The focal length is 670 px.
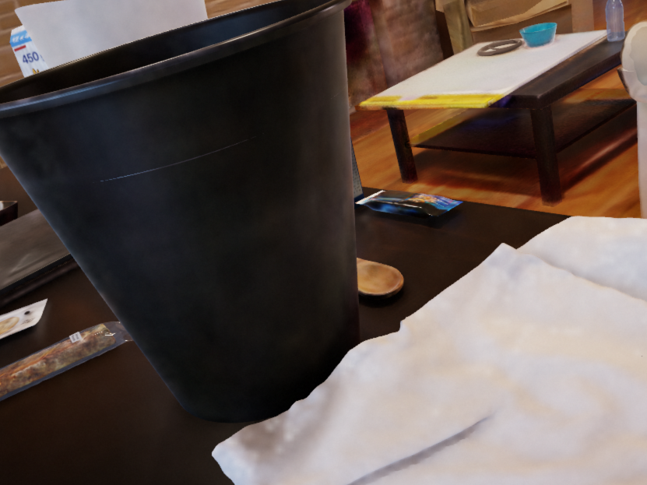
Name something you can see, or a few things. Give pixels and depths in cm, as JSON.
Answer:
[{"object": "blue packet", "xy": [385, 199], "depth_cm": 79.6}, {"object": "wooden utensil", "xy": [384, 285], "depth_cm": 63.9}, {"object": "black bin", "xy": [199, 212], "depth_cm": 40.3}, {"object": "wrapped snack bar", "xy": [39, 364], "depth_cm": 64.2}]

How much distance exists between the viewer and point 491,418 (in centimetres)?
42.9

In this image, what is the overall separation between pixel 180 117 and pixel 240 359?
0.597 ft

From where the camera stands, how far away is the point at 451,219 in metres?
0.743

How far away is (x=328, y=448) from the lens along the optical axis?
419 millimetres

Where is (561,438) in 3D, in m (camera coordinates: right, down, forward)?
(0.139, 0.115, 0.395)

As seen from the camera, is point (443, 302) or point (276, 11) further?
point (276, 11)

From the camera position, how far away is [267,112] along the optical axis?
0.393m

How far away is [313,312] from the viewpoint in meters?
0.479

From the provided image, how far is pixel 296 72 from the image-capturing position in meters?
0.398

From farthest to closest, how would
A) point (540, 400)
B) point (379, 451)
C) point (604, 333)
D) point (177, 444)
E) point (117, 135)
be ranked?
point (177, 444) → point (604, 333) → point (540, 400) → point (379, 451) → point (117, 135)

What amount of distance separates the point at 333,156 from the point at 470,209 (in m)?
0.342

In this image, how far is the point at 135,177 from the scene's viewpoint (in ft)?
1.265

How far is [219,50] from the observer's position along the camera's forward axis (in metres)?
0.355

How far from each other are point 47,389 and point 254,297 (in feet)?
0.991

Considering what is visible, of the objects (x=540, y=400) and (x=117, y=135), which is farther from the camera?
(x=540, y=400)

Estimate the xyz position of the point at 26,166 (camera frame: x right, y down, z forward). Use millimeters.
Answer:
(-181, -46, 409)

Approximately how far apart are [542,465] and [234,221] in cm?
22.8
